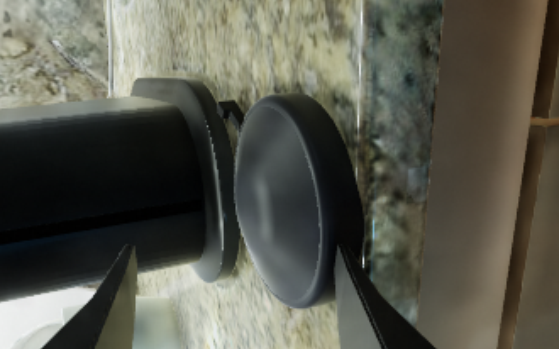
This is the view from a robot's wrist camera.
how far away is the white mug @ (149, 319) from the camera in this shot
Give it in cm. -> It's roughly 47.9 cm from the lens.
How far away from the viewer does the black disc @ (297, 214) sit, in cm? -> It's about 17.4 cm away.
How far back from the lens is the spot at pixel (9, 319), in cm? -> Approximately 65.2 cm.
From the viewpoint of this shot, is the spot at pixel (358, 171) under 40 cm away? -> yes
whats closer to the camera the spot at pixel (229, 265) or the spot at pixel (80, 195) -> The nearer one is the spot at pixel (80, 195).
